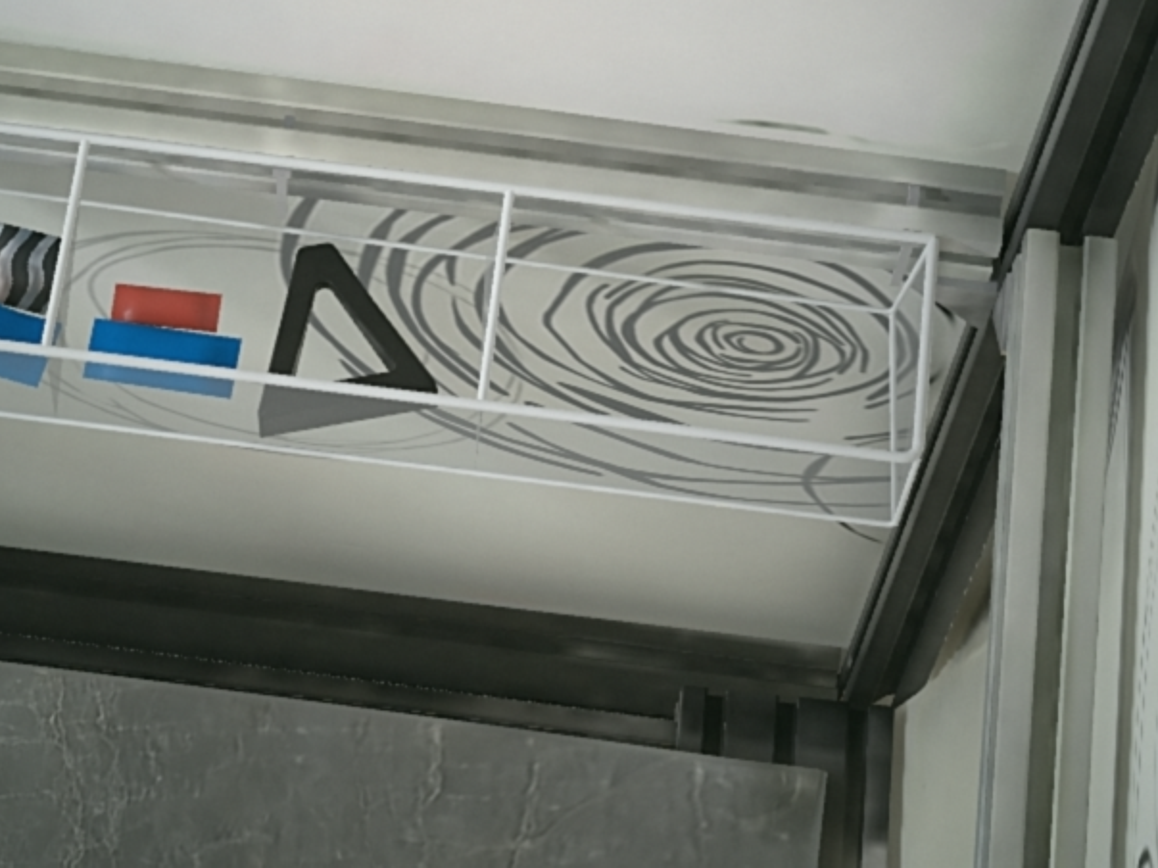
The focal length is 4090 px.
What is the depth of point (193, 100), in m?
1.360
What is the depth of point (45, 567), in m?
1.755
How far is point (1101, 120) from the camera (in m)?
1.276
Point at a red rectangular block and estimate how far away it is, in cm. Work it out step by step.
Location: (173, 304)
Endpoints: (113, 302), (218, 313)
Span in pixels = sqrt((218 - 113)**2 + (313 - 302)**2) = 106 px
Real span ~ 3.6 cm
Depth = focal length * real span / span in pixels = 4090 * 3.6 / 106 = 138.9 cm
